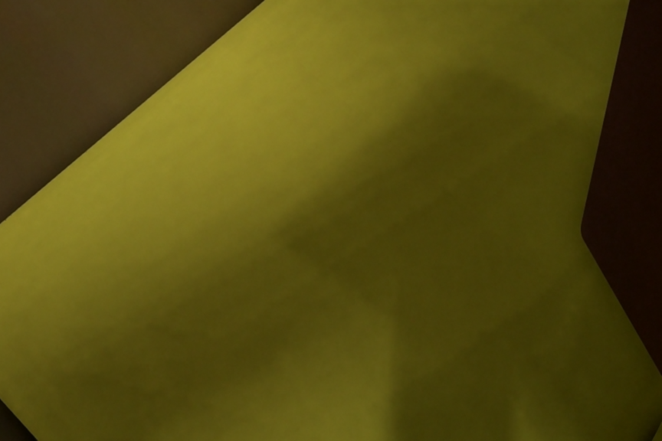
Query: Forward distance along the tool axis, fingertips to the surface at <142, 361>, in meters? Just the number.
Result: 0.015
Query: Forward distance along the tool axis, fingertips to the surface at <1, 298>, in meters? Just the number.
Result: 0.022
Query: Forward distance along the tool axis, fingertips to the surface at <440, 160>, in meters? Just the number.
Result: 0.035
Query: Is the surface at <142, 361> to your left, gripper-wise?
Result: yep
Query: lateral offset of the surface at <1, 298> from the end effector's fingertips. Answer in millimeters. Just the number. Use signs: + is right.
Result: -30
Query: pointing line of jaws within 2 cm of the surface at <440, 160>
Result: nope
